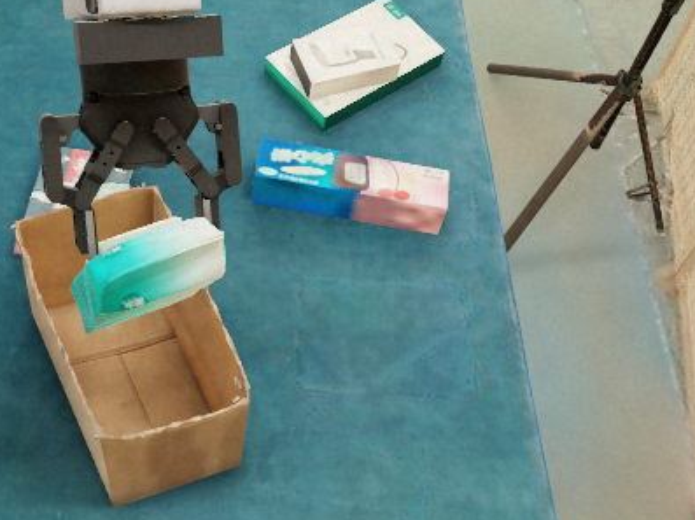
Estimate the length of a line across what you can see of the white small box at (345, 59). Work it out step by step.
Actual size ≈ 11.5 cm
Edges: (295, 71), (393, 49)
Size in the image = √((393 − 295)² + (71 − 49)²) = 100 px
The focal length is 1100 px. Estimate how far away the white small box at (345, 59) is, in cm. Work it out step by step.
Distance from the camera = focal length × actual size ÷ size in the image = 1100 × 11.5 ÷ 100 = 126.5 cm
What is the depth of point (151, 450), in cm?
92.7
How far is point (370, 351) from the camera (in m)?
1.116
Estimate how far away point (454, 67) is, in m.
1.333
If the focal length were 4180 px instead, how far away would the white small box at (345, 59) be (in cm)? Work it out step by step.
Distance from the camera = focal length × actual size ÷ size in the image = 4180 × 11.5 ÷ 100 = 480.7 cm
